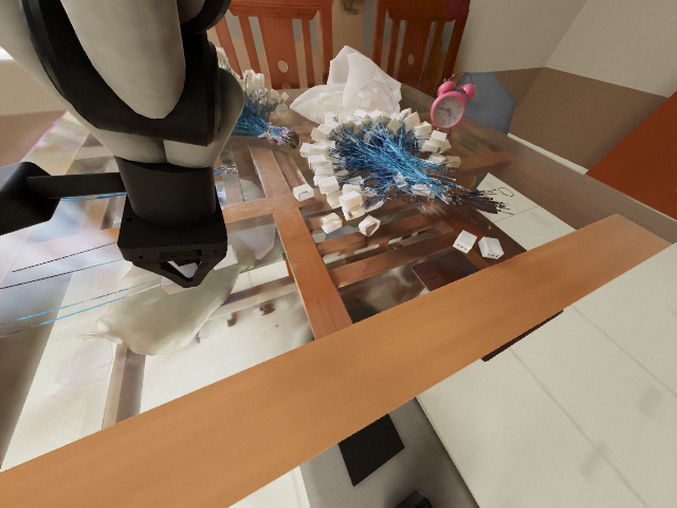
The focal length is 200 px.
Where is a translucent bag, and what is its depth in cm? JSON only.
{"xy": [348, 83], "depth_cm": 51.4}
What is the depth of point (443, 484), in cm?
64.4
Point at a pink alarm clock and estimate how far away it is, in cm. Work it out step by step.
Pixel: (447, 118)
Edge pixels: (436, 92), (465, 108)
Size in pixels = √((465 - 436)² + (108 - 92)²) = 33 px
Real size ≈ 9.2 cm
Distance from the camera = focal length × real size / size in pixels = 200 × 9.2 / 33 = 55.8 cm
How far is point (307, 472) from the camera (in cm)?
64.3
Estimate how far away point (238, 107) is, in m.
0.118
